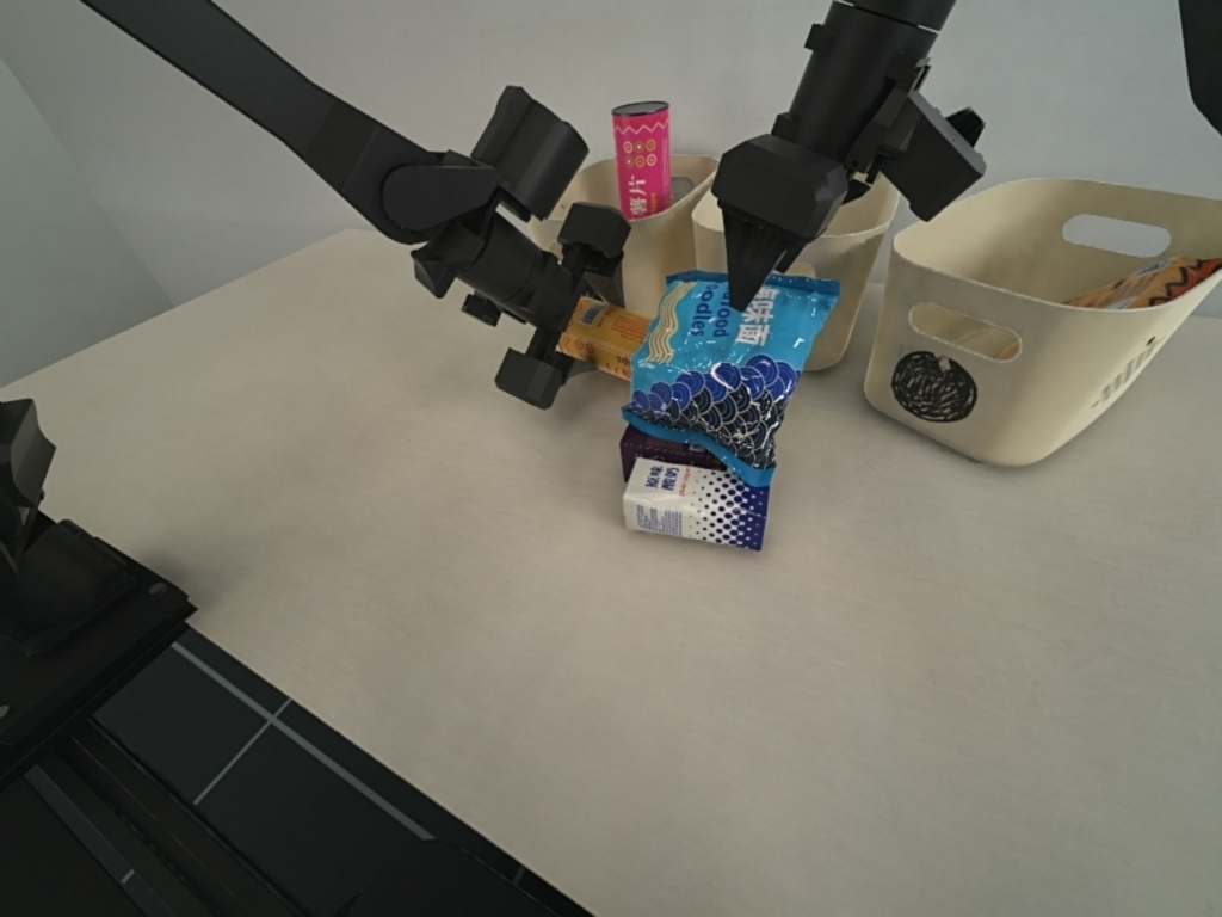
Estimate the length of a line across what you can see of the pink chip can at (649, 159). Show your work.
Real size ≈ 6.6 cm
Edge pixels: (615, 162), (670, 158)
Apparent size = √((670 - 615)² + (162 - 158)²) = 55 px
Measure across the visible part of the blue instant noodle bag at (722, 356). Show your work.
Real size ≈ 12.9 cm
Edge pixels: (648, 328), (797, 384)
Apparent size = √((797 - 648)² + (384 - 328)²) = 159 px
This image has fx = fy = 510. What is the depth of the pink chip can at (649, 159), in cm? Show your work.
Depth = focal length · real size / apparent size = 510 · 6.6 / 55 = 61.2 cm
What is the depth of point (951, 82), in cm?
52.3
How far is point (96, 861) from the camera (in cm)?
27.9
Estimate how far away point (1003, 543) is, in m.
0.361
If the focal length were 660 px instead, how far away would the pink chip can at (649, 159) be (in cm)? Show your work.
Depth = focal length · real size / apparent size = 660 · 6.6 / 55 = 79.2 cm
